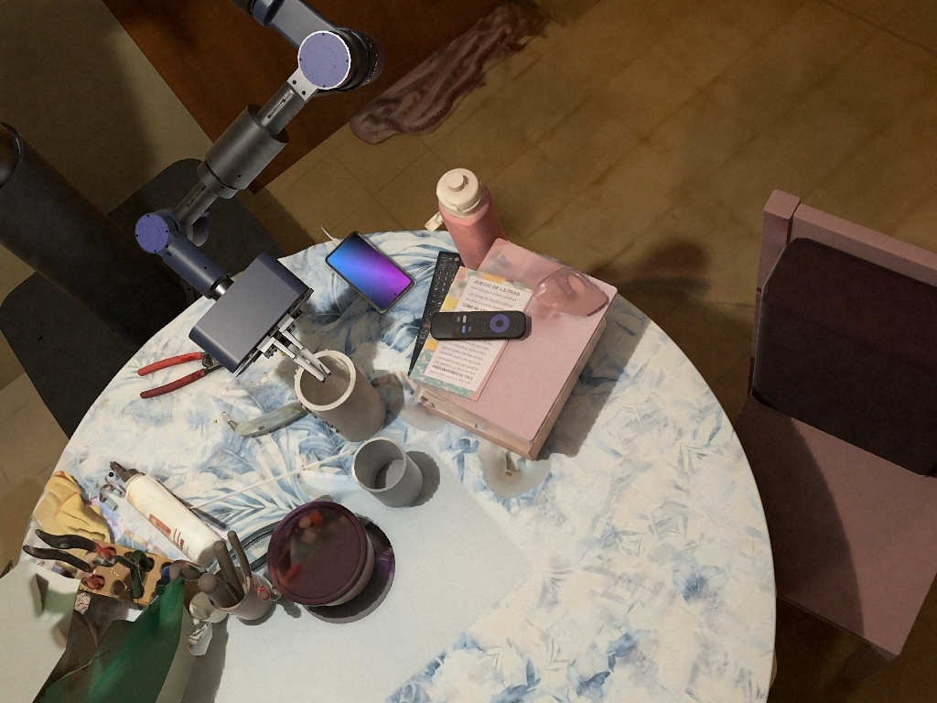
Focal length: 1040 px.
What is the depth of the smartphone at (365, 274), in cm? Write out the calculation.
Real size ≈ 7.7 cm
Opposite edges: (354, 288), (384, 254)
Size in pixels = √((384 - 354)² + (288 - 254)²) = 45 px
Distance from the camera = focal length × real size / size in pixels = 1040 × 7.7 / 45 = 178.0 cm
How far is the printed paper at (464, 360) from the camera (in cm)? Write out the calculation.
Real size ≈ 11.2 cm
Opposite edges: (423, 346), (493, 370)
Size in pixels = √((493 - 423)² + (370 - 346)²) = 74 px
Distance from the camera = focal length × real size / size in pixels = 1040 × 11.2 / 74 = 157.4 cm
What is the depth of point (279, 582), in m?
1.47
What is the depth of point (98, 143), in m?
2.32
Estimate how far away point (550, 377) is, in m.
1.46
